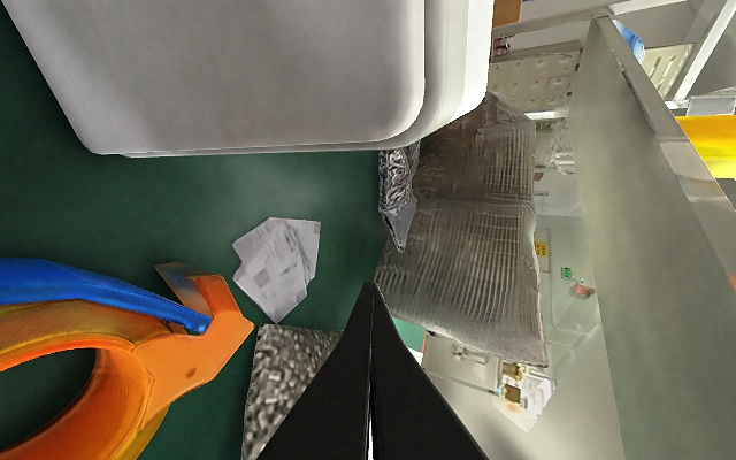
**Tell me how far it is between the orange tape dispenser at 82,305 and the point at 94,61. Report lengths in cm.**
10.1

**Tell me how far it is between the point at 411,167 and the light grey paper at 274,283. Report lengths in cm.**
43.5

**Tell me how far it is between the point at 496,166 and the point at 329,44. Report lengths in cm.**
63.7

**Tell me how far it is between the point at 112,346 and the point at 405,192. Report lengths in cm.**
43.8

**Tell me how far into the scene the orange tape dispenser at 82,305 sits, measured from the camera. Report lengths in cm.**
11.2

**Estimate the distance between the camera and the point at 94,61. Report lengths in cm.**
10.1

**I want to know how far the light grey paper at 274,283 is from the camera. Report lengths in cm.**
27.7

**Tell me the distance from the camera to the point at 496,166. Report lengths in cm.**
60.5

